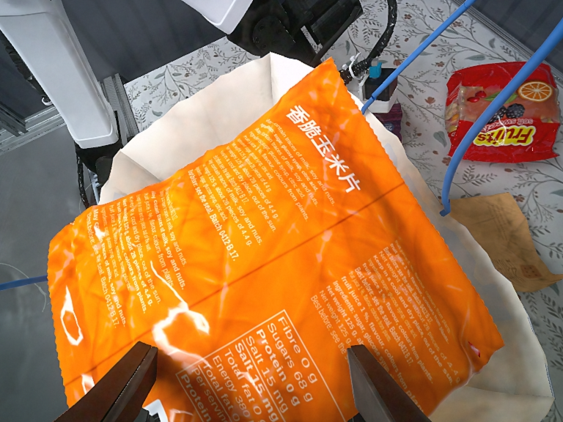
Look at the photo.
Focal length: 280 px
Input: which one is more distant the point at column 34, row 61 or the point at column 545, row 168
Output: point at column 545, row 168
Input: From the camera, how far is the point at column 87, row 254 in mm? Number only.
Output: 95
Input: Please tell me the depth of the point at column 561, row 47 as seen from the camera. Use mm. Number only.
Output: 554
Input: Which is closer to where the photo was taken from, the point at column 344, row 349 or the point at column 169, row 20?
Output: point at column 344, row 349
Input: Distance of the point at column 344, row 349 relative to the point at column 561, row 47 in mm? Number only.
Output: 738
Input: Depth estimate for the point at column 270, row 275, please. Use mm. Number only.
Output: 83
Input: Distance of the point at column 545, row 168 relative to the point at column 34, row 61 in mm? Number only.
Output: 698
